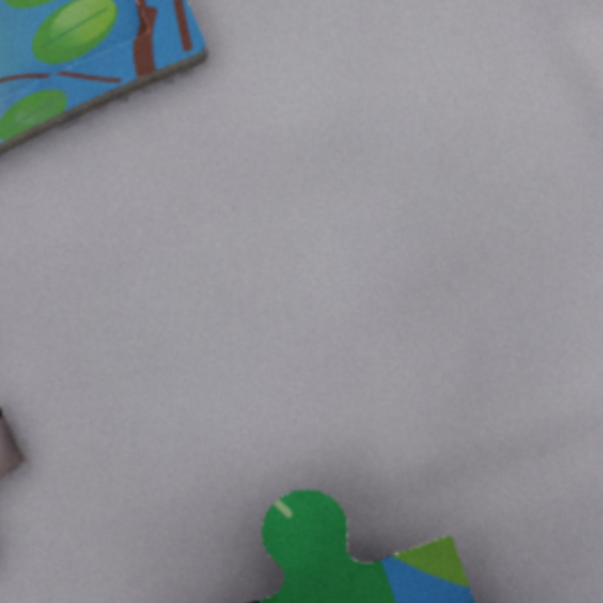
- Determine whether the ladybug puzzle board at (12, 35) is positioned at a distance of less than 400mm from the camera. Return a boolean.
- true
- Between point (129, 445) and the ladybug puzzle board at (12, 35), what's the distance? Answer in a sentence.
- The distance is about 108mm.
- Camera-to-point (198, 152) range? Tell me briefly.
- 163mm.
